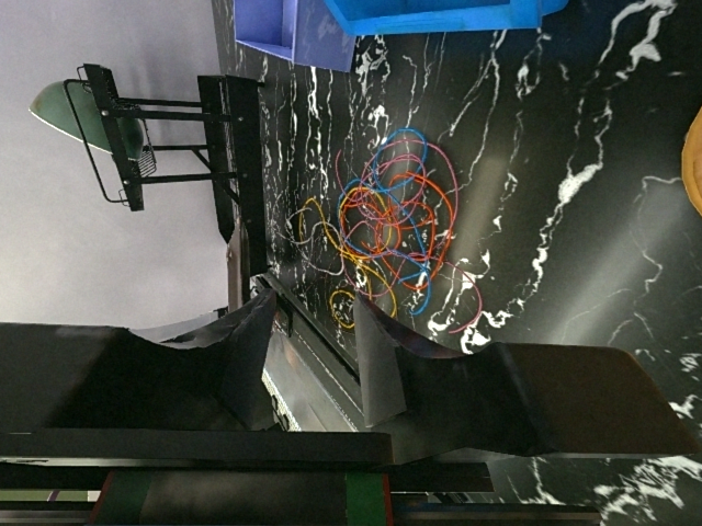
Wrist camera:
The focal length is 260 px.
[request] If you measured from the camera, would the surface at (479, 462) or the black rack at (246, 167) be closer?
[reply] The surface at (479, 462)
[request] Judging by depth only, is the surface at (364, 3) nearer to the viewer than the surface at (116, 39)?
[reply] Yes
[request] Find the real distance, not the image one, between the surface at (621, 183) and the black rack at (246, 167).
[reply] 0.496m
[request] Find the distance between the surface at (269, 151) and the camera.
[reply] 0.505m
